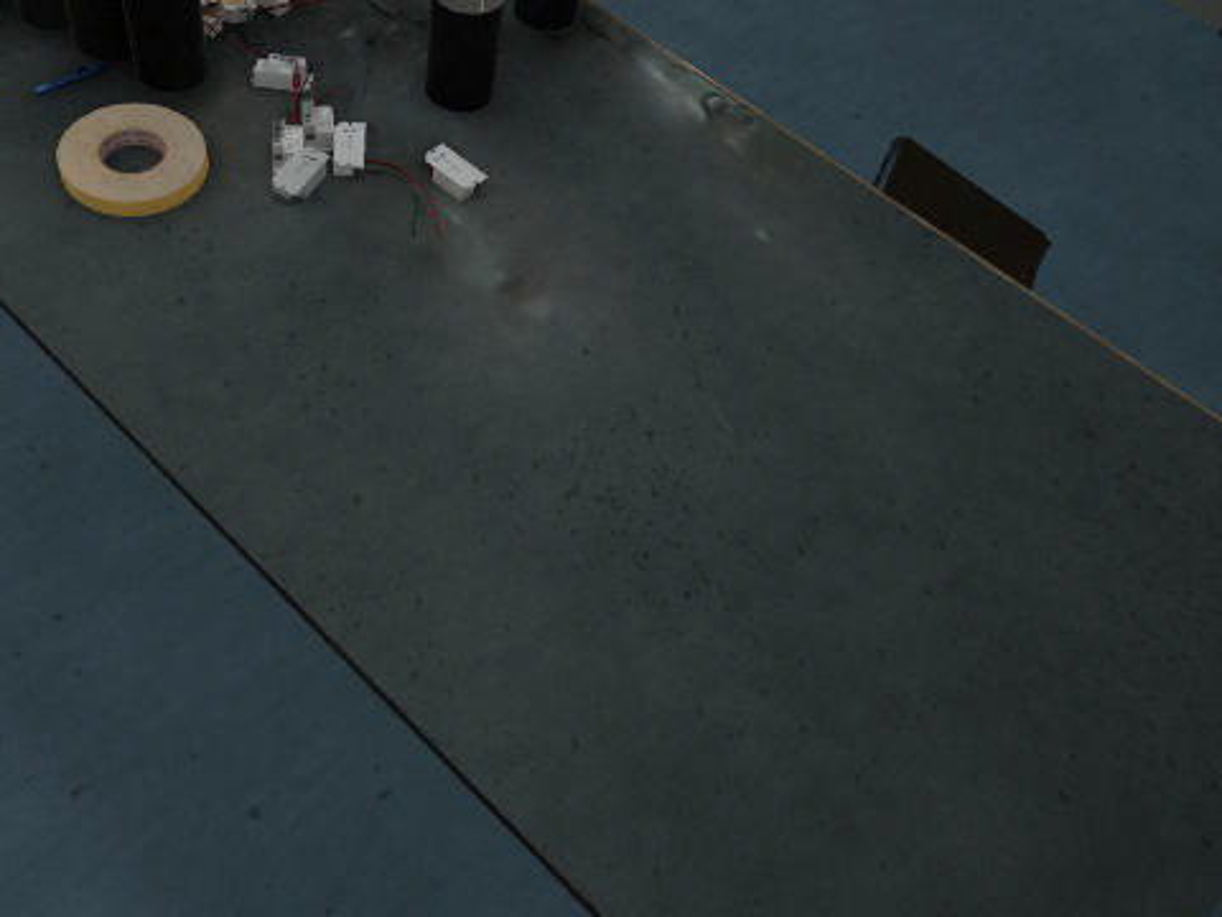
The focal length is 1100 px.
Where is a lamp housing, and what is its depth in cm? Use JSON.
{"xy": [159, 24], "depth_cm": 150.4}
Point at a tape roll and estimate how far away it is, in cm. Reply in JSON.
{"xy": [75, 159], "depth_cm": 146.9}
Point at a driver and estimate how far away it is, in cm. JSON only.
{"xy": [306, 161], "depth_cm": 150.9}
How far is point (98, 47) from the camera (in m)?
1.600
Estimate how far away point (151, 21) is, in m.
1.501
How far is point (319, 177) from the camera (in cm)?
152.0
